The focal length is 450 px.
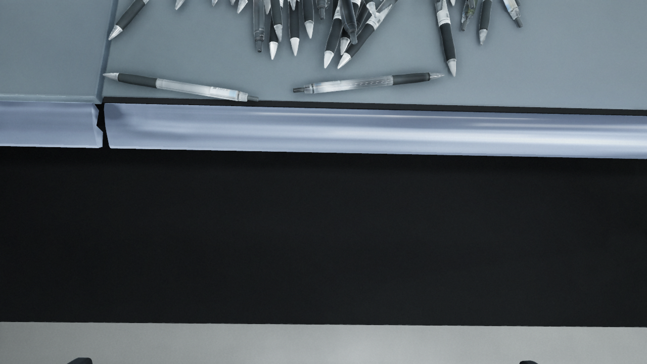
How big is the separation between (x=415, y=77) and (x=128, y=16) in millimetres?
273

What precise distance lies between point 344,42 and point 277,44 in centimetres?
6.3

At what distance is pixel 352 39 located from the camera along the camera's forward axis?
0.40 m

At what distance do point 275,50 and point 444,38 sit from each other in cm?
16.1

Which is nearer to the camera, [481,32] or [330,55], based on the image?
[330,55]

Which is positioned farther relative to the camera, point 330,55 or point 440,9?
point 440,9

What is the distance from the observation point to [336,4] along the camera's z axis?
0.44m

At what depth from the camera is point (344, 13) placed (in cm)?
41.1

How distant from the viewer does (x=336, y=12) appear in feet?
1.39

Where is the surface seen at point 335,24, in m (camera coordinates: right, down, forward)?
(0.011, -0.145, 0.416)

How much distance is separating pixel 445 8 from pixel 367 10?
7.6 cm

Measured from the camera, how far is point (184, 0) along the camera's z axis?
1.395ft

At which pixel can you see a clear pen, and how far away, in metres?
(369,81), 0.413 metres

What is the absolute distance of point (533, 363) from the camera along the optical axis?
0.10 meters

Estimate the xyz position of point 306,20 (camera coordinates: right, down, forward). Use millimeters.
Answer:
(-16, -150, 420)

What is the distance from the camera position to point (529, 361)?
0.10m

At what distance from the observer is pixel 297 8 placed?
429mm
